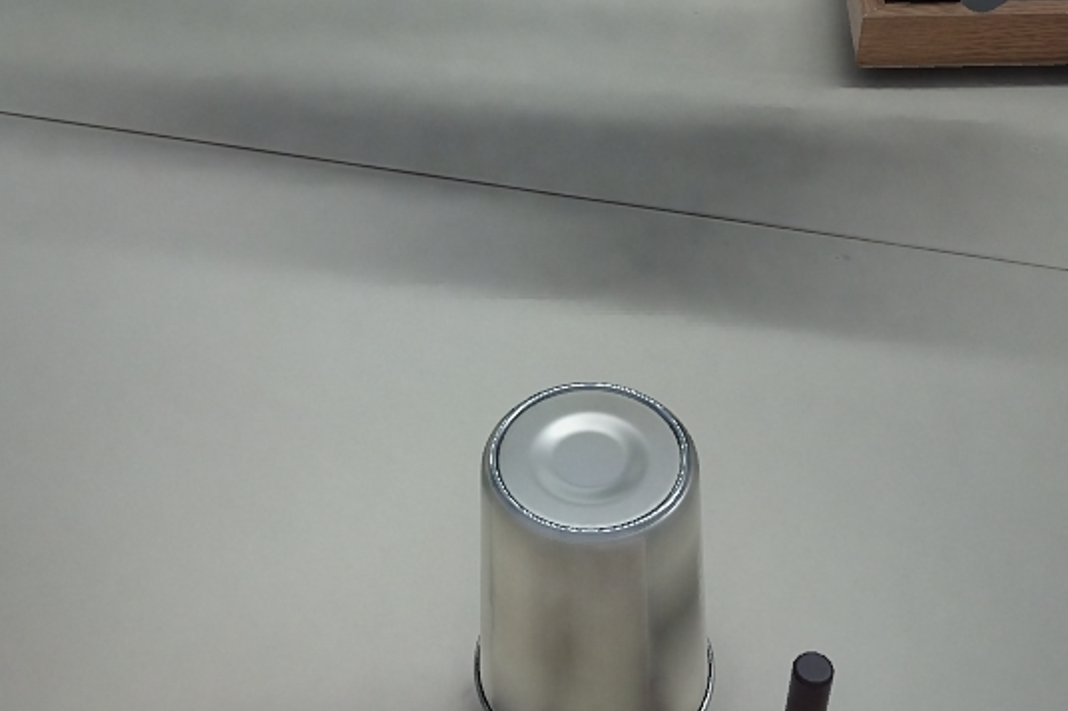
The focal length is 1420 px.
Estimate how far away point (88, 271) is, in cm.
52.7
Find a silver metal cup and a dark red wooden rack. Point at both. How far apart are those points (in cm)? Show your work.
Silver metal cup: pixel (566, 572), depth ≈ 29.6 cm
Dark red wooden rack: pixel (803, 710), depth ≈ 27.8 cm
Gap across the image ≈ 5.1 cm
Depth gap = 29.6 − 27.8 = 1.8 cm
Straight-line distance = √(gap across the image² + depth gap²) = √(5.1² + 1.8²) = 5.4 cm
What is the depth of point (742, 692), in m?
0.383
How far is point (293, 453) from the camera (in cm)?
45.7
